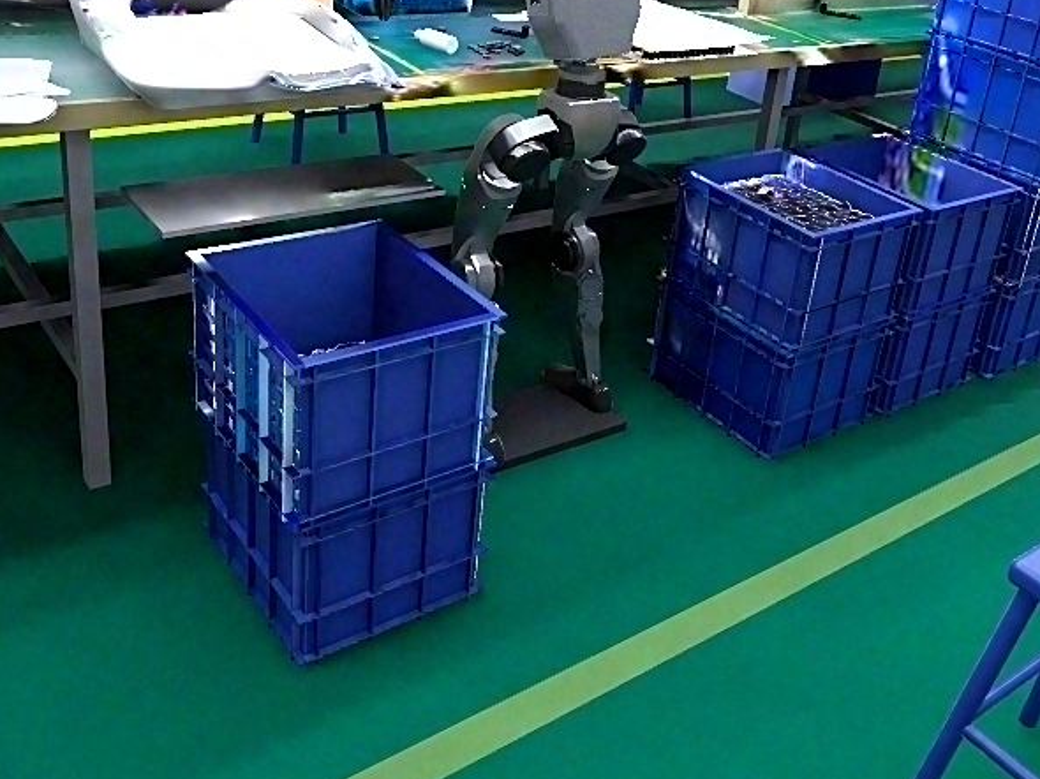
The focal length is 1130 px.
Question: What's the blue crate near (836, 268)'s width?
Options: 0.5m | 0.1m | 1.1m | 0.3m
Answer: 0.5m

